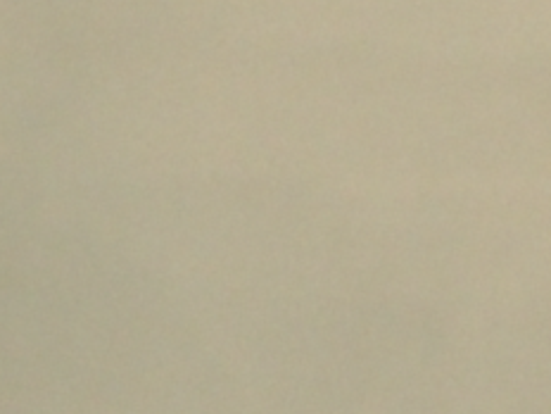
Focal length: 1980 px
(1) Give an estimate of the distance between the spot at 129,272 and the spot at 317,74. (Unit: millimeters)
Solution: ~13 mm
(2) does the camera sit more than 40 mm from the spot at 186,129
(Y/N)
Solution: Y
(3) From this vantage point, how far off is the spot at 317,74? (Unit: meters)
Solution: ~0.090 m
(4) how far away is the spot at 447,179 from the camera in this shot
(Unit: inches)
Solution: ~3.4 in
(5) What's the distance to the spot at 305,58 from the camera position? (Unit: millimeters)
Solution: ~91 mm
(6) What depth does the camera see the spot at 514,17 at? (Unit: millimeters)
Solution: ~92 mm
